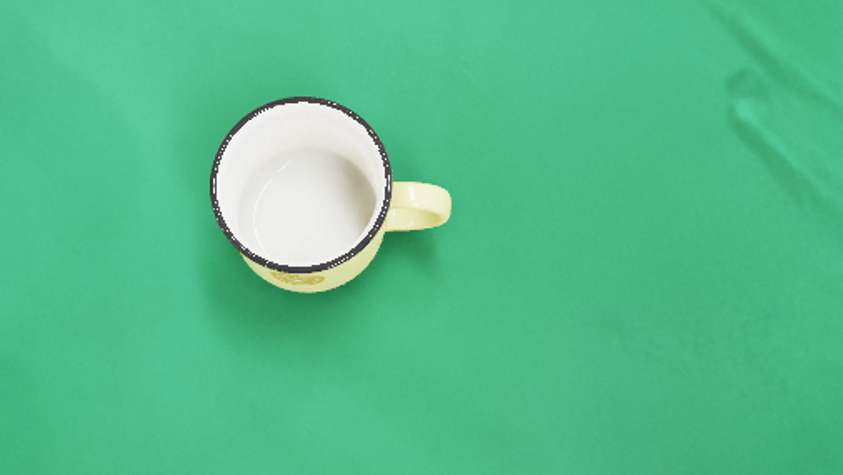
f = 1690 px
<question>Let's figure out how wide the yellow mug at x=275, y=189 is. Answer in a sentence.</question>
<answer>I'd put it at 10.5 centimetres.</answer>
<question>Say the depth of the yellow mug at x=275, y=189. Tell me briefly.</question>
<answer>Close to 96.4 centimetres.</answer>
